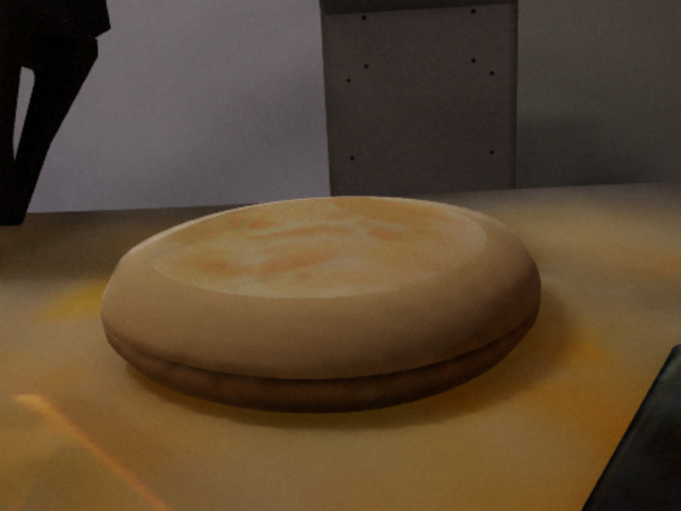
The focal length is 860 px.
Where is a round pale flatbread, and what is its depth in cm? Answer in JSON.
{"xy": [356, 327], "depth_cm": 18.1}
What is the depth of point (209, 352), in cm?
18.7
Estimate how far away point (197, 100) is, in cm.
199.0
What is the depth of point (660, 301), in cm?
23.1
